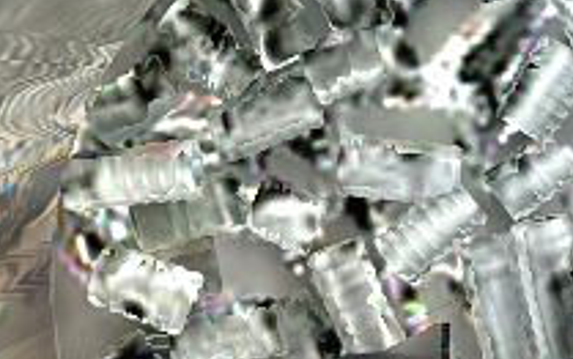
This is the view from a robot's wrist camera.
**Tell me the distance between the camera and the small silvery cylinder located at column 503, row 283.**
around 195 millimeters

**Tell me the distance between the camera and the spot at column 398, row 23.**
around 205 millimeters

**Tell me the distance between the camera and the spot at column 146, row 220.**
around 200 millimeters

